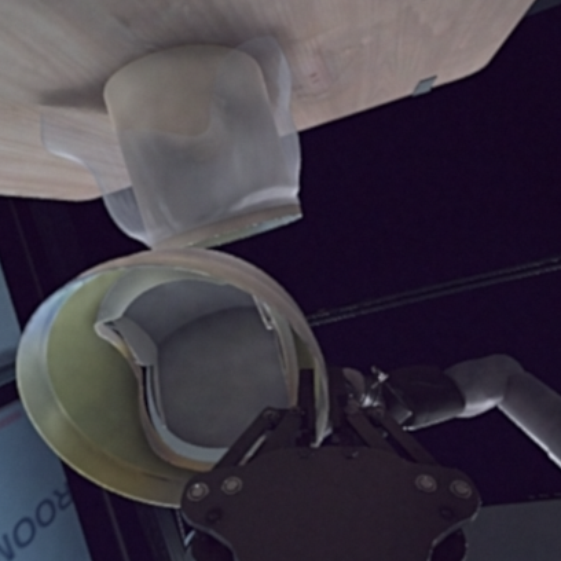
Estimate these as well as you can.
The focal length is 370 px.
Between the surface at (25,532) and the tabletop bin at (224,113), the one more in the foreground is the tabletop bin at (224,113).
The surface at (15,127) and the tabletop bin at (224,113) are 0.20 m apart.
Along the camera's viewing axis, the surface at (142,519) is 1.54 m out.
Measured from the camera, the surface at (223,296) is 0.23 m away.
The surface at (363,337) appears at a camera distance of 1.52 m.
The depth of the surface at (139,523) is 1.55 m.
In the real scene, the surface at (223,296) and the surface at (139,523) are separated by 1.72 m, point to point.
The camera sees the surface at (15,127) at a depth of 0.32 m.
